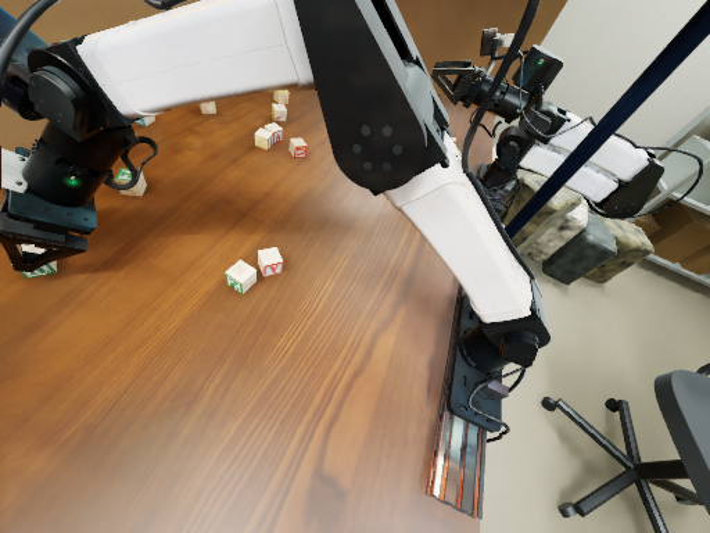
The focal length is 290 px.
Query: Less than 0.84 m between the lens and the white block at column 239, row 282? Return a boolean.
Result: True
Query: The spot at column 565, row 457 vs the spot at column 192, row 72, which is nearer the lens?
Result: The spot at column 192, row 72.
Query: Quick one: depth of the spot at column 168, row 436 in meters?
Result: 0.304 m.
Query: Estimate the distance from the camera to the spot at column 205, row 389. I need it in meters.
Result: 0.338 m.
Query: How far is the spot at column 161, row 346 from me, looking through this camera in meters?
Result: 0.354 m.
